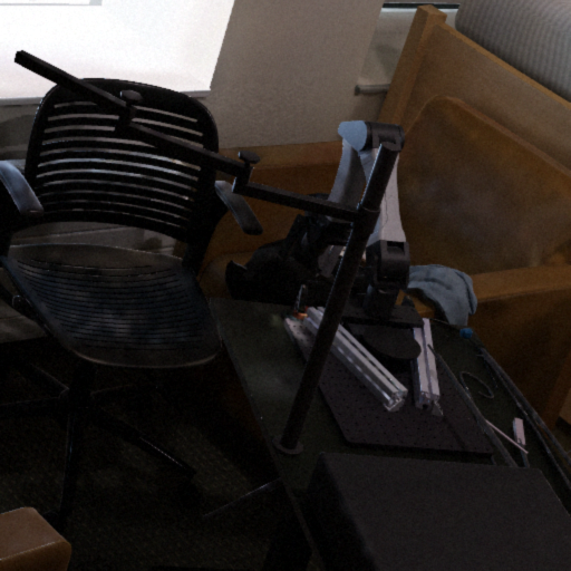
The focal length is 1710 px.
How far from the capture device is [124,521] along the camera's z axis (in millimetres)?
3954

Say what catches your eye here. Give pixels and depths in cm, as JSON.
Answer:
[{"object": "black office chair", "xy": [138, 321], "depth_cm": 386.4}, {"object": "light blue cloth", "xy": [446, 289], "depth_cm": 382.9}]

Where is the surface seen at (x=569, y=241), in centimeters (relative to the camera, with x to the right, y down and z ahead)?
(70.3, -10.9, 422.8)

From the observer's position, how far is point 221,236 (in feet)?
14.010

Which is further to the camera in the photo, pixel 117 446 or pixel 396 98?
pixel 396 98

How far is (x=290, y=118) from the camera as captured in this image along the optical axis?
4622 mm

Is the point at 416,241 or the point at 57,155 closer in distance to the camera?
the point at 57,155

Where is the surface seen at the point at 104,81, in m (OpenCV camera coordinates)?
(-0.413, -0.464, 3.888)

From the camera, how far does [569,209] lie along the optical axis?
420.1 cm

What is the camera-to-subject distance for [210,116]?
12.973 ft

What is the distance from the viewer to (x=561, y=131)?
439.7cm

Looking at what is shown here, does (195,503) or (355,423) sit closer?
(355,423)

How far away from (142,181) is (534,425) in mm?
1158

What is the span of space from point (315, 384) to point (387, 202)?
1.968 ft

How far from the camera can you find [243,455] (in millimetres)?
4341

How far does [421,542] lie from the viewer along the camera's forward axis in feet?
8.954

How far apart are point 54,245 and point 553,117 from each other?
134.3cm

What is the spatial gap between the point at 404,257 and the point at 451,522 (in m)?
0.750
